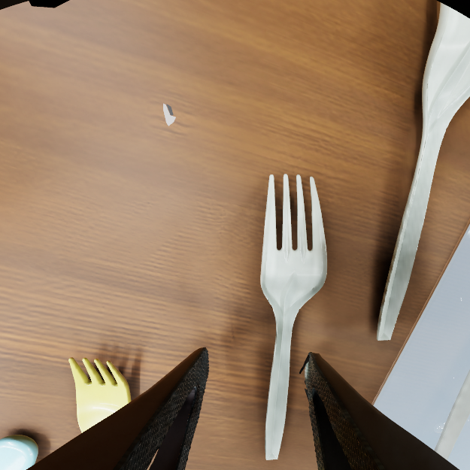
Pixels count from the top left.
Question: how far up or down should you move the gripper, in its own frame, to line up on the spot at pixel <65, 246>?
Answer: 5.3cm up

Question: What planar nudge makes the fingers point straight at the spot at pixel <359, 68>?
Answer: 4.1cm right; 12.3cm up

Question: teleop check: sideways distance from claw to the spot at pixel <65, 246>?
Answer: 8.4cm left

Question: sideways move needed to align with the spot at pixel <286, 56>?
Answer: 1.1cm right

